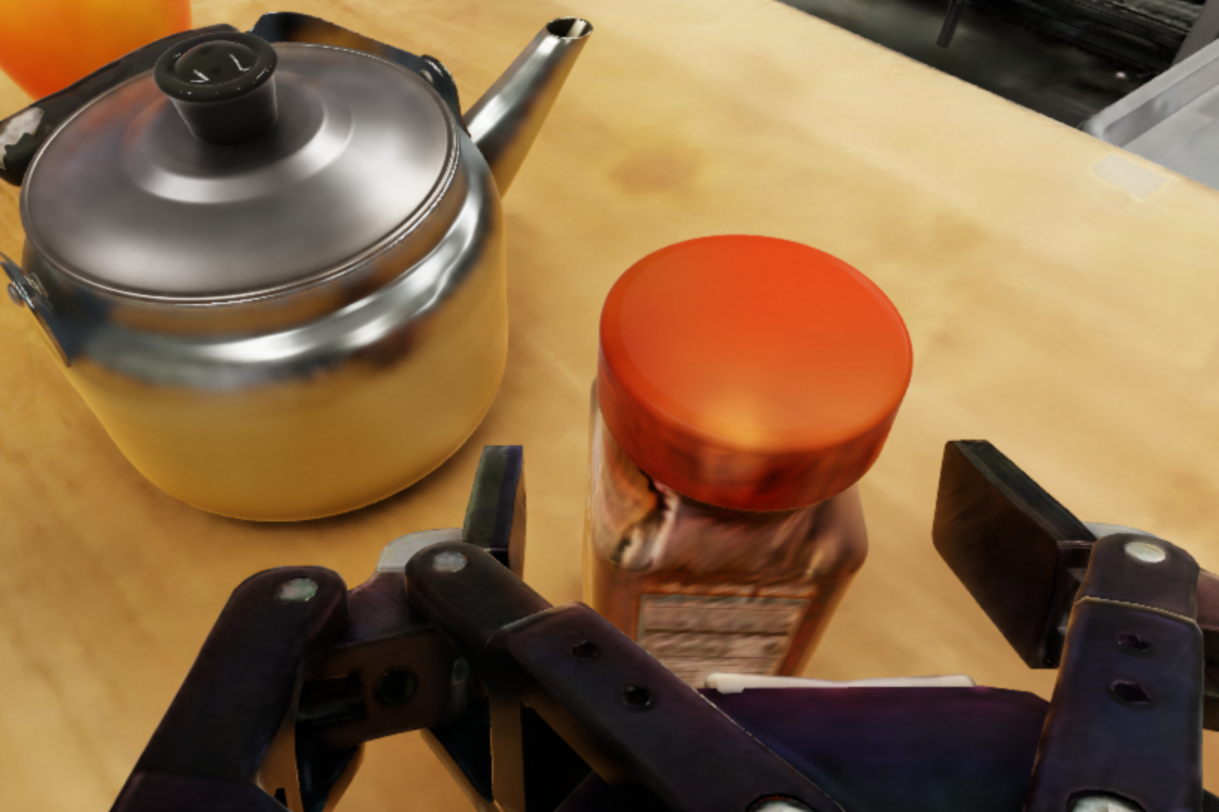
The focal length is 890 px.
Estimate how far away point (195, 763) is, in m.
0.083
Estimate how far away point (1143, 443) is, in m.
0.240
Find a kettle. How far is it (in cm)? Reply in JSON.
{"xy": [184, 383], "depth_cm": 18.0}
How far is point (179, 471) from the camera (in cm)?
20.7
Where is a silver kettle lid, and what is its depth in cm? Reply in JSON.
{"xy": [233, 179], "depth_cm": 18.4}
